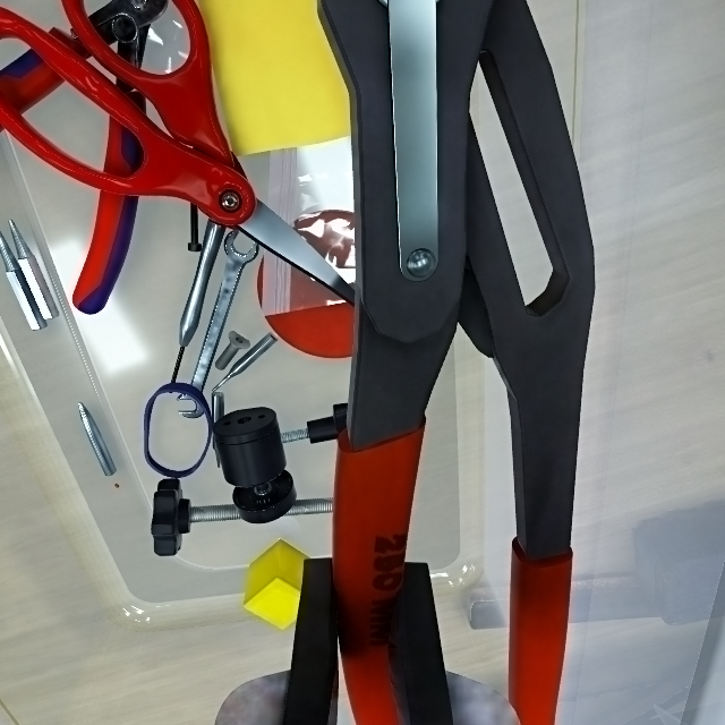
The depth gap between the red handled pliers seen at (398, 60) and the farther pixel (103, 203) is 13 centimetres.
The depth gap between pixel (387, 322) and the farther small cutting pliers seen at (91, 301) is 12 centimetres.
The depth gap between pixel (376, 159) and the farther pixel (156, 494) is 17 centimetres.
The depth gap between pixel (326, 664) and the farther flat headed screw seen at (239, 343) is 13 centimetres.
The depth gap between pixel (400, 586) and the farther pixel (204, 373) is 12 centimetres.
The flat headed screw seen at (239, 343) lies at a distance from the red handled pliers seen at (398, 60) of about 17 centimetres.
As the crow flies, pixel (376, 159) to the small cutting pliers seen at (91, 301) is 17 centimetres.
